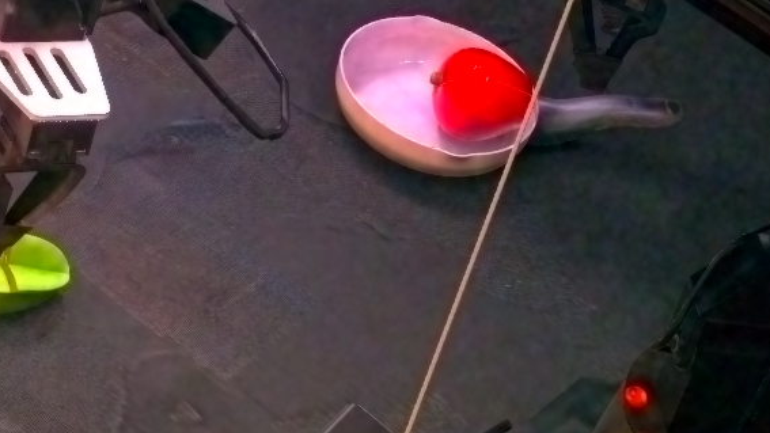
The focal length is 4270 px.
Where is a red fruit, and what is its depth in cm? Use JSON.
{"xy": [456, 68], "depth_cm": 238.8}
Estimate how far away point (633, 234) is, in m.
2.390
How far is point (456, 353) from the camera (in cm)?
227.6
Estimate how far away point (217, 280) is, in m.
2.276
